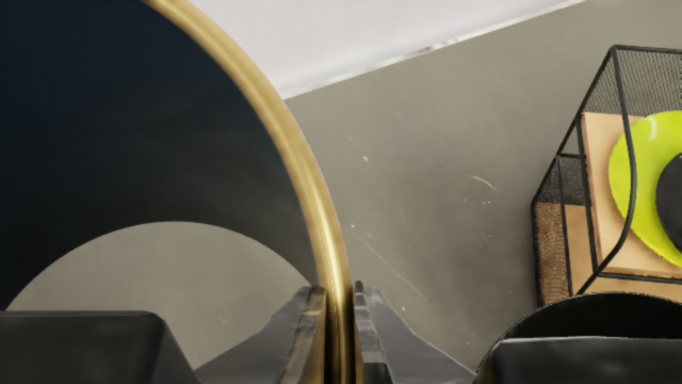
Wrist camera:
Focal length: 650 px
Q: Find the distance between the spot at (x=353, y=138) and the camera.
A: 778 millimetres
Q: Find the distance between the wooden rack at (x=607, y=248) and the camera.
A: 512 millimetres
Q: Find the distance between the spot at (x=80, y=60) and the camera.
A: 226 millimetres
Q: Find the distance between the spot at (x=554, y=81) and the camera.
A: 826 millimetres
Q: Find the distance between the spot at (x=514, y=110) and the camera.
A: 802 millimetres
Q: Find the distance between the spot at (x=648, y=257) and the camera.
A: 508 millimetres
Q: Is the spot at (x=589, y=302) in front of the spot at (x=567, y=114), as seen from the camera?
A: yes
